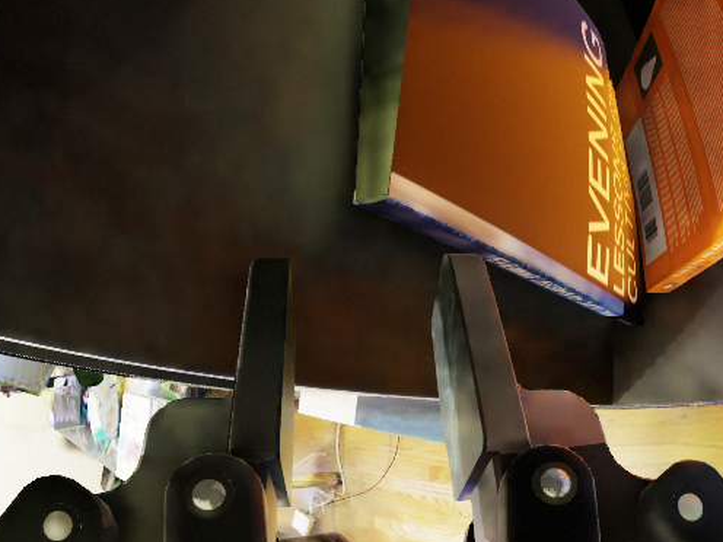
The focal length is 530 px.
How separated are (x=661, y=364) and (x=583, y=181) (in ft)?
0.44

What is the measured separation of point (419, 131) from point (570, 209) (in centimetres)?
10.2

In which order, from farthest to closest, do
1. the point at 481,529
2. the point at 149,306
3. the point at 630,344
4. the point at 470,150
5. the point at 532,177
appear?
the point at 630,344 → the point at 532,177 → the point at 470,150 → the point at 149,306 → the point at 481,529

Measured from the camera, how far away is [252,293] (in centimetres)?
8.2

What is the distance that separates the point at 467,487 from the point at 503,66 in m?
0.15

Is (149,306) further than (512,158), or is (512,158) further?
(512,158)

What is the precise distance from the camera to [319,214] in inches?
5.27

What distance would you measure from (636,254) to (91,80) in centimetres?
30.2

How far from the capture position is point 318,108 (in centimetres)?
13.8

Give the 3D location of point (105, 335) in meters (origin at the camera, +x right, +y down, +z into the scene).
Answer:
(-0.047, 0.012, 0.090)

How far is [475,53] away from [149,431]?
0.15 meters

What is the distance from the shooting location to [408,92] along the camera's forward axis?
13.9 centimetres

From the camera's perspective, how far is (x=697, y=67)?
0.660 ft

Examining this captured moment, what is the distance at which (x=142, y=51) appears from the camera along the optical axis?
0.330ft

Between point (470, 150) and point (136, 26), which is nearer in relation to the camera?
point (136, 26)

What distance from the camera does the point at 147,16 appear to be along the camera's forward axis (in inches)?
4.02

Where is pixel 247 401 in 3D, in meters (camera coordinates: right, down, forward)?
(-0.015, 0.017, 0.068)

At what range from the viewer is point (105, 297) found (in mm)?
91

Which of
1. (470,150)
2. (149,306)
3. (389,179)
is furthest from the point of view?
(470,150)

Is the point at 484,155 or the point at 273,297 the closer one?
the point at 273,297

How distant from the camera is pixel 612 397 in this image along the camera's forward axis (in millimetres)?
294

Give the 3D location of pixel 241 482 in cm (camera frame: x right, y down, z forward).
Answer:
(-1.4, 2.5, 5.7)

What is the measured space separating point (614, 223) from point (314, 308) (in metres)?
0.20
